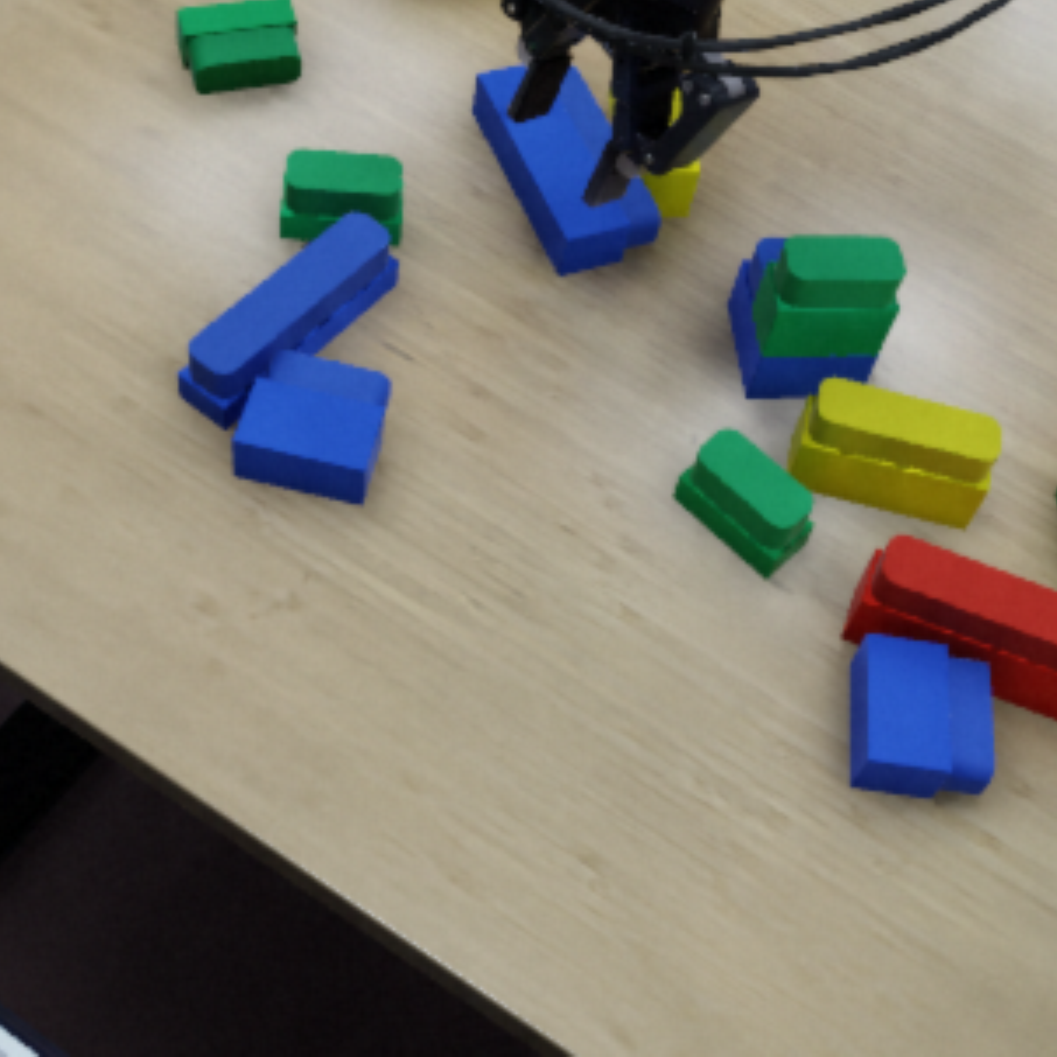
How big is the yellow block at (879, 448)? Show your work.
Actual span ≈ 9.7 cm
Opposite edges: (794, 427), (990, 476)
Span in pixels = √((990 - 794)² + (476 - 427)²) = 202 px
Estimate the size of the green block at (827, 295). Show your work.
Actual span ≈ 7.0 cm
Opposite edges: (756, 295), (895, 295)
Span in pixels = 895 - 756 = 139 px
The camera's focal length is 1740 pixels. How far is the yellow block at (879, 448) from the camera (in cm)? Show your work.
Depth = focal length × actual span / span in pixels = 1740 × 9.7 / 202 = 83.6 cm
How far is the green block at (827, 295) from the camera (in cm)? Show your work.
Depth = focal length × actual span / span in pixels = 1740 × 7.0 / 139 = 87.6 cm
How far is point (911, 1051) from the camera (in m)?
0.72
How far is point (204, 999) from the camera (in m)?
1.41
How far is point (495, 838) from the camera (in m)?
0.75
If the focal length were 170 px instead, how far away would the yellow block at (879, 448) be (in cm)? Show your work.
Depth = focal length × actual span / span in pixels = 170 × 9.7 / 202 = 8.2 cm
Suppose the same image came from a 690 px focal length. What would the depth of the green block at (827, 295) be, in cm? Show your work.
Depth = focal length × actual span / span in pixels = 690 × 7.0 / 139 = 34.7 cm
